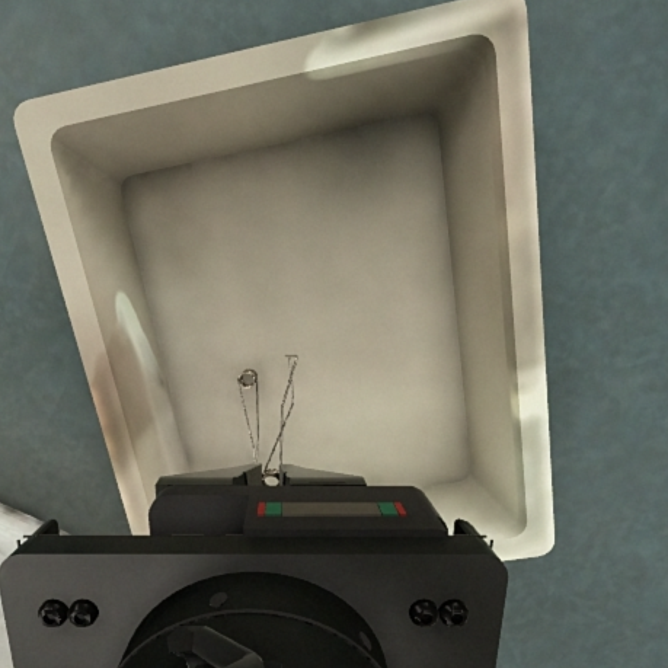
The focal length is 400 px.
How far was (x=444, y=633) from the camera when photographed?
0.256ft

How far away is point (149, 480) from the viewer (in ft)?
0.596

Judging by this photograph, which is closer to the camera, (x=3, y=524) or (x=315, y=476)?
(x=315, y=476)

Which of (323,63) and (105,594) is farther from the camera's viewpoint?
(323,63)

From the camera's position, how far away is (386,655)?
77 mm

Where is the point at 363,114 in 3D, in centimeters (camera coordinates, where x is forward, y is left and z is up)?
(21.3, -1.2, 10.5)

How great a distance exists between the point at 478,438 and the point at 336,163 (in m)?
0.170

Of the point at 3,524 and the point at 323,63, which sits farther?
the point at 3,524

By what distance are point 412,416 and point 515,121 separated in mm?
148

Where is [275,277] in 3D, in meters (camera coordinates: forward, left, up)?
(0.226, 0.034, 0.030)

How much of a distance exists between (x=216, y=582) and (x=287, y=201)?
195 mm

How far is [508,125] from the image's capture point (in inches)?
6.98

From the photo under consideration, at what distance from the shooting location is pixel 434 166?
23.0 centimetres

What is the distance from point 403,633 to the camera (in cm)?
7.7

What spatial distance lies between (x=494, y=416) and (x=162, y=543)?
0.181 m

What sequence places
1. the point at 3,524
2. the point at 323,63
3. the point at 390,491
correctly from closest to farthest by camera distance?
the point at 390,491 → the point at 323,63 → the point at 3,524

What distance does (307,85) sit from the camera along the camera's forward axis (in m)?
0.177

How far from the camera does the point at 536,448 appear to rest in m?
0.190

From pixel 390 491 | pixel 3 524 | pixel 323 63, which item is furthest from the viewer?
pixel 3 524

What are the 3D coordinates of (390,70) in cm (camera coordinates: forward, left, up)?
(18.3, -2.1, 10.6)

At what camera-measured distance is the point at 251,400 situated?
231 millimetres

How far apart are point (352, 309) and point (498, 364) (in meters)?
0.080

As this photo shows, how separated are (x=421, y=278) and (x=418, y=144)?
0.068 m
